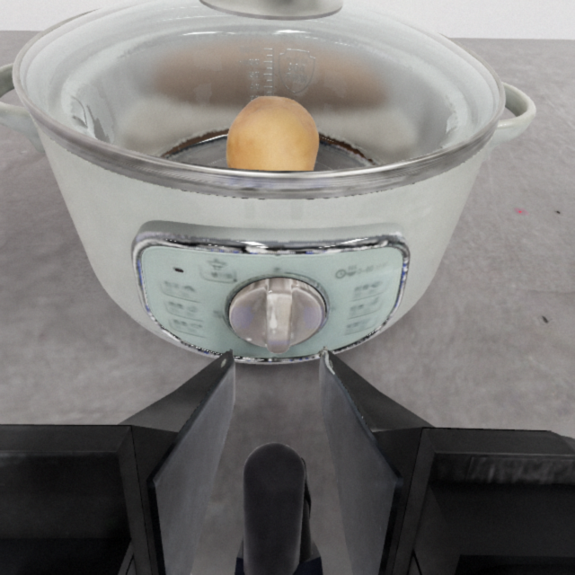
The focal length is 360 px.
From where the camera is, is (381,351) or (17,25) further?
(17,25)

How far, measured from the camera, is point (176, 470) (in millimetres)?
73

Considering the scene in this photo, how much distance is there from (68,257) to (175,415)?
249 millimetres

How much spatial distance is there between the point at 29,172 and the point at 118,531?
0.395 meters

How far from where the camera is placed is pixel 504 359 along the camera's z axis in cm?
24.0

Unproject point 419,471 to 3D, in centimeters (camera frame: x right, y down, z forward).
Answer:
(2.1, 3.0, 5.9)

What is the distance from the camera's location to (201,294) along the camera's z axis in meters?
0.145

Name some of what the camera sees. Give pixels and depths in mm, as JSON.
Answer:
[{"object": "clear glass lid", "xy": [126, 92], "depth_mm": 128}]

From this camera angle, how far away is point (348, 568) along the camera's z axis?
0.165 m

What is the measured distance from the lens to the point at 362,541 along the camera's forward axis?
0.266ft

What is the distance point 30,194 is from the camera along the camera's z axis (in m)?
0.327

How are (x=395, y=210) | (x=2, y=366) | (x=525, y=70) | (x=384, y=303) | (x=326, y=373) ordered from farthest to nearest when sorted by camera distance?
(x=525, y=70) → (x=2, y=366) → (x=384, y=303) → (x=395, y=210) → (x=326, y=373)

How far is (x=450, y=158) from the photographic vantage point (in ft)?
0.437

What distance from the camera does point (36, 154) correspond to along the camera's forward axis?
1.209 ft

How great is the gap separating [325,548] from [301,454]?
0.140ft

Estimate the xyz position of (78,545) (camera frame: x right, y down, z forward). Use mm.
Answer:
(-32, 39, 55)

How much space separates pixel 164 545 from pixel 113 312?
0.206 meters

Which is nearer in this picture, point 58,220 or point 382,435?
point 382,435
